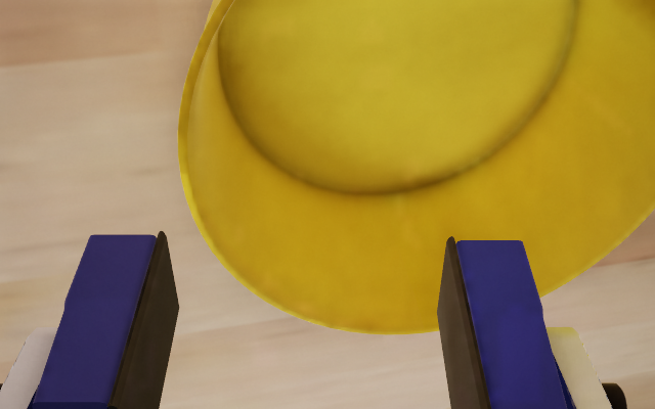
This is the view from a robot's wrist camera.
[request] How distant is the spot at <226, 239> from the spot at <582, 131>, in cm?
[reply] ~10 cm
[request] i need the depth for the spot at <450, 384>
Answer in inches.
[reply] ~4 in
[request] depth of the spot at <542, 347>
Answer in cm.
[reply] ~10 cm
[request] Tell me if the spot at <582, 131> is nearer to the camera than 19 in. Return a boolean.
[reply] True
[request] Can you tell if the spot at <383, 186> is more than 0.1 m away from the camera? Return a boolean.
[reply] True
